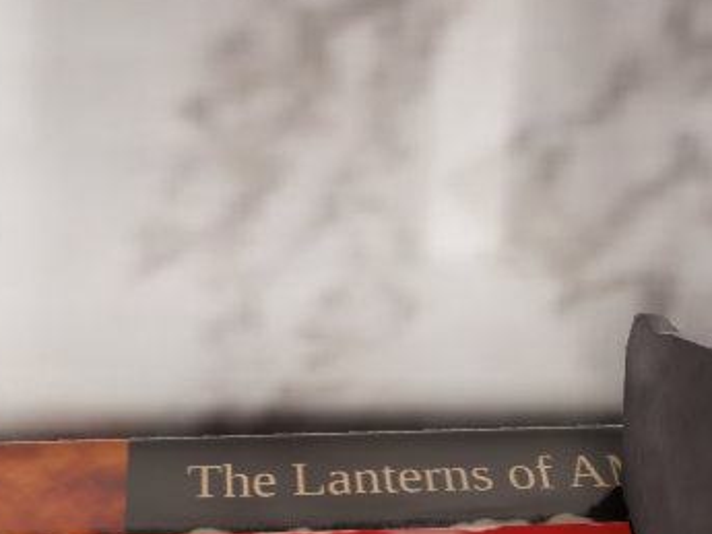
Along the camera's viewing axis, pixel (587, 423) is 0.141 m out.
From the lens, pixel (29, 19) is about 0.117 m away.
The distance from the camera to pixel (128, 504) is 0.132 m.
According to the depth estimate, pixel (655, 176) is 0.128 m from the camera.
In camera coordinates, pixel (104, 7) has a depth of 0.117 m.
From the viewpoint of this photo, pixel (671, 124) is 0.126 m away.
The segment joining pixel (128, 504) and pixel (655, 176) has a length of 0.050 m.
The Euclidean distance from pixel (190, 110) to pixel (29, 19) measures 0.014 m.
